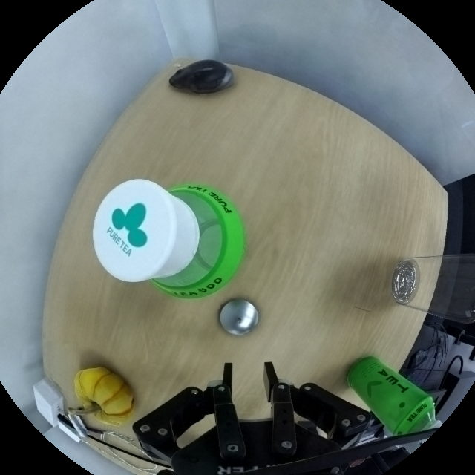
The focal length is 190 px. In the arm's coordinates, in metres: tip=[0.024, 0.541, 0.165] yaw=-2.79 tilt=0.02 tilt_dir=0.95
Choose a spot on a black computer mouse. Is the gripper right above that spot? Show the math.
Black computer mouse: at (217, 78)
Where the gripper would land: (246, 333)
Gap right in the picture ≈ -0.045 m
Gap up in the picture ≈ 0.409 m
Picture right, in the arm's axes = (cos(yaw), sin(yaw)) = (cos(-2.79), sin(-2.79)) = (-0.939, -0.344)
Picture up, in the arm's axes = (-sin(yaw), cos(yaw)) = (0.344, -0.939)
Move = gap right · picture right + gap up · picture up = -0.045 · (-0.939, -0.344) + 0.409 · (0.344, -0.939) = (0.183, -0.369) m
Target = tip + move = (0.024, 0.541) + (0.183, -0.369) = (0.207, 0.172) m
Length of the move = √(0.183² + (-0.369)²) = 0.412 m
Lined up (within 0.02 m)? 0.412 ≥ 0.02, so no
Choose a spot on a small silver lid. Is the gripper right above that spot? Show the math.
Small silver lid: at (235, 320)
Where the gripper would land: (246, 333)
Gap right in the picture ≈ -0.014 m
Gap up in the picture ≈ 0.024 m
Picture right, in the arm's axes = (cos(yaw), sin(yaw)) = (cos(-2.79), sin(-2.79)) = (-0.939, -0.344)
Picture up, in the arm's axes = (-sin(yaw), cos(yaw)) = (0.344, -0.939)
Move = gap right · picture right + gap up · picture up = -0.014 · (-0.939, -0.344) + 0.024 · (0.344, -0.939) = (0.021, -0.018) m
Target = tip + move = (0.024, 0.541) + (0.021, -0.018) = (0.045, 0.523) m
Length of the move = √(0.021² + (-0.018)²) = 0.028 m
Lined up (within 0.02 m)? 0.028 ≥ 0.02, so no
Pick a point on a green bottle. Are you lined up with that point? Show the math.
Green bottle: at (377, 375)
Where the gripper would land: (246, 333)
Gap right in the picture ≈ 0.194 m
Gap up in the picture ≈ -0.075 m
Picture right, in the arm's axes = (cos(yaw), sin(yaw)) = (cos(-2.79), sin(-2.79)) = (-0.939, -0.344)
Picture up, in the arm's axes = (-sin(yaw), cos(yaw)) = (0.344, -0.939)
Move = gap right · picture right + gap up · picture up = 0.194 · (-0.939, -0.344) + (-0.075) · (0.344, -0.939) = (-0.208, 0.004) m
Target = tip + move = (0.024, 0.541) + (-0.208, 0.004) = (-0.184, 0.545) m
Length of the move = √((-0.208)² + 0.004²) = 0.208 m
Lined up (within 0.02 m)? 0.208 ≥ 0.02, so no
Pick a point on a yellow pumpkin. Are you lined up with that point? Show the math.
Yellow pumpkin: at (101, 386)
Where the gripper would land: (246, 333)
Gap right in the picture ≈ -0.230 m
Gap up in the picture ≈ -0.110 m
Picture right, in the arm's axes = (cos(yaw), sin(yaw)) = (cos(-2.79), sin(-2.79)) = (-0.939, -0.344)
Picture up, in the arm's axes = (-sin(yaw), cos(yaw)) = (0.344, -0.939)
Move = gap right · picture right + gap up · picture up = -0.230 · (-0.939, -0.344) + (-0.110) · (0.344, -0.939) = (0.178, 0.182) m
Target = tip + move = (0.024, 0.541) + (0.178, 0.182) = (0.202, 0.723) m
Length of the move = √(0.178² + 0.182²) = 0.255 m
Lined up (within 0.02 m)? 0.255 ≥ 0.02, so no
